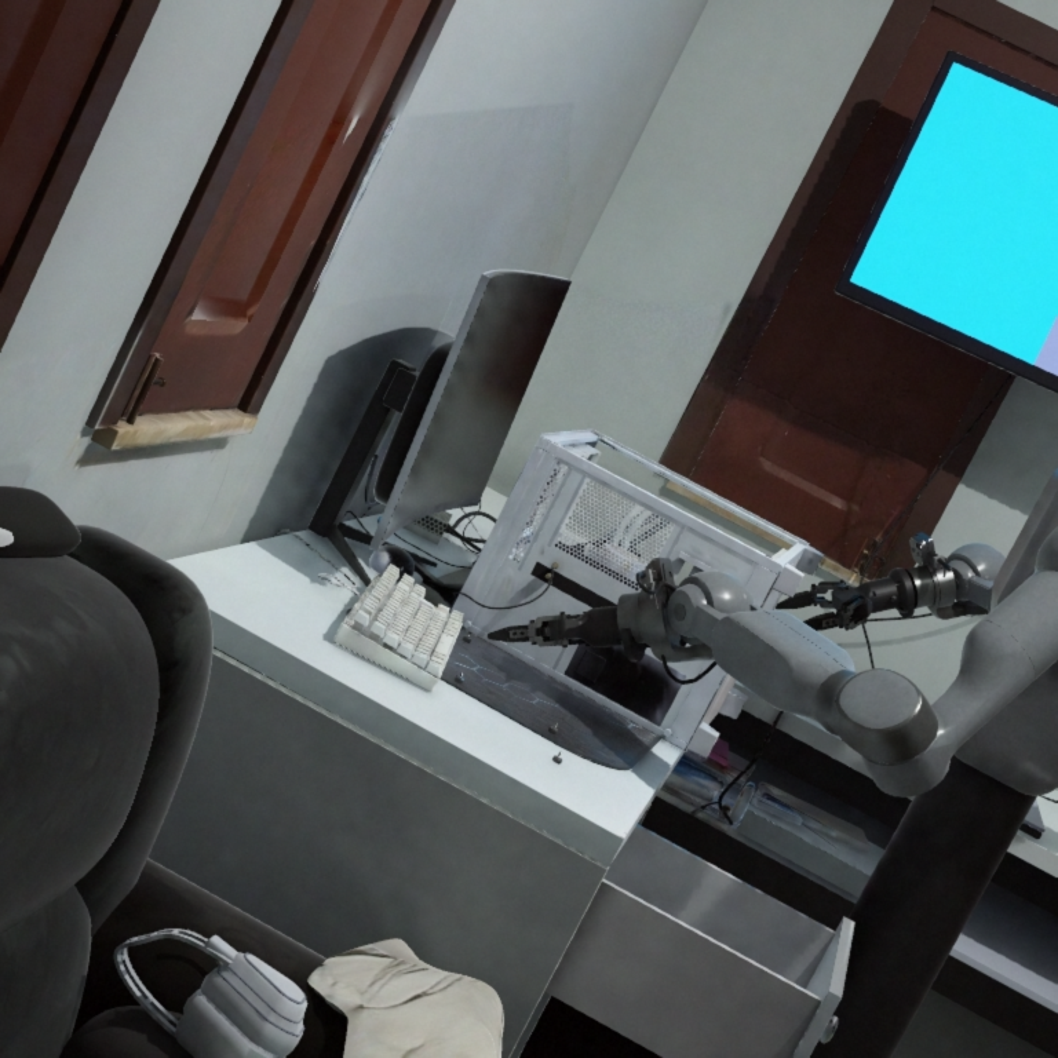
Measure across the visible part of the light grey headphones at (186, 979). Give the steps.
Actual size: about 18.1 cm
Edges: (128, 940), (290, 1051)
Apparent size = sqrt((290 - 128)^2 + (1051 - 940)^2) = 196 px
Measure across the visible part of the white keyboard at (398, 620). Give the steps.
Actual size: about 12.7 cm
Edges: (357, 600), (453, 648)
Apparent size = sqrt((453 - 357)^2 + (648 - 600)^2) = 107 px
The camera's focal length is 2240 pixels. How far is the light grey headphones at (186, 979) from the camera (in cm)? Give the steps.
Distance from the camera = focal length * actual size / apparent size = 2240 * 18.1 / 196 = 206.9 cm
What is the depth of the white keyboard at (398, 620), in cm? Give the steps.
Distance from the camera = focal length * actual size / apparent size = 2240 * 12.7 / 107 = 265.9 cm
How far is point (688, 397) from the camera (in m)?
4.06
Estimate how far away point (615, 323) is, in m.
4.07
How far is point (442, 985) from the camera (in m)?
2.21
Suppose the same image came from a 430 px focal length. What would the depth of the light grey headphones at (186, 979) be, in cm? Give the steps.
Distance from the camera = focal length * actual size / apparent size = 430 * 18.1 / 196 = 39.7 cm
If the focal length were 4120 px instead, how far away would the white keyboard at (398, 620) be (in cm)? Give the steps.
Distance from the camera = focal length * actual size / apparent size = 4120 * 12.7 / 107 = 489.0 cm
